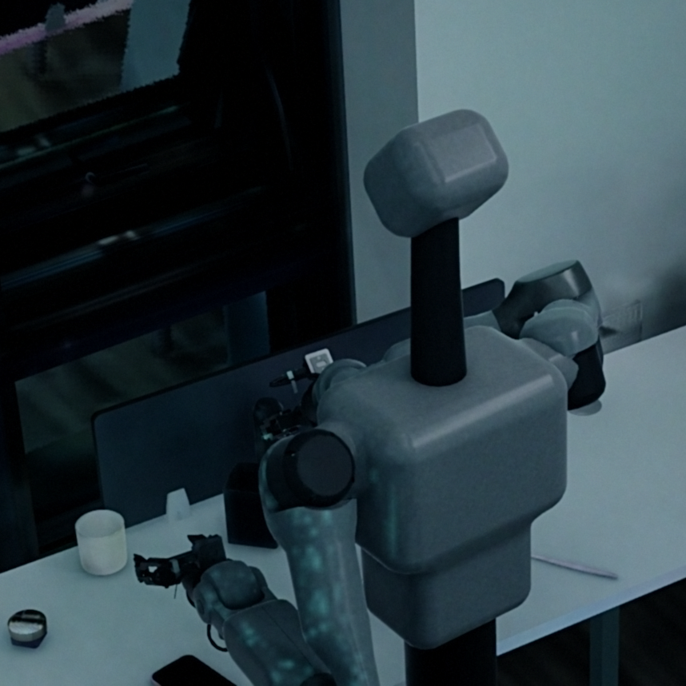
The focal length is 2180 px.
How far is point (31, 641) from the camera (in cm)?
342.6
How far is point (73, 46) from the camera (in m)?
3.962
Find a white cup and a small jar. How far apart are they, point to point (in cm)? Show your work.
White cup: pixel (97, 525), depth ~ 362.8 cm
Small jar: pixel (21, 634), depth ~ 341.4 cm
Offset in the image plane ~ 18.4 cm
Depth offset = 362.8 - 341.4 = 21.4 cm
Straight-line distance = sqrt(offset in the image plane**2 + depth offset**2) = sqrt(18.4**2 + 21.4**2) = 28.2 cm
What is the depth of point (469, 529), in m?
2.847
